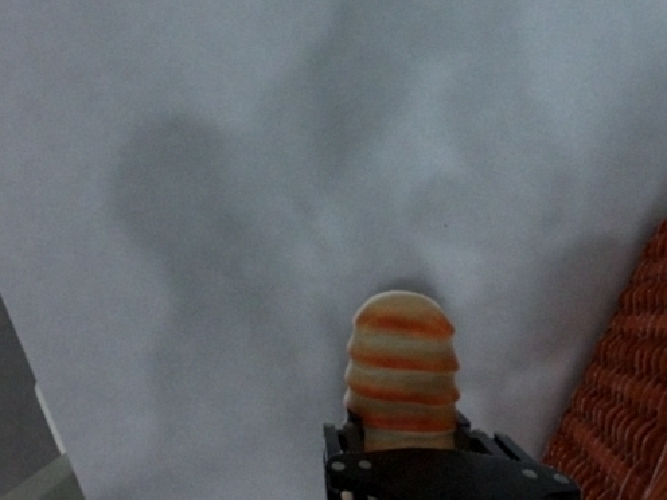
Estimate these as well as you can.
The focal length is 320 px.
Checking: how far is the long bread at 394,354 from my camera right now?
Around 16.5 centimeters.
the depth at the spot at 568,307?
Depth: 23.5 centimeters.
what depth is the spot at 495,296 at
That's 23.3 centimeters.
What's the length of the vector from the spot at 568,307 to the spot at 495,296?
5.2 centimeters or so.
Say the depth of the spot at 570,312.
Roughly 23.5 centimeters from the viewpoint.
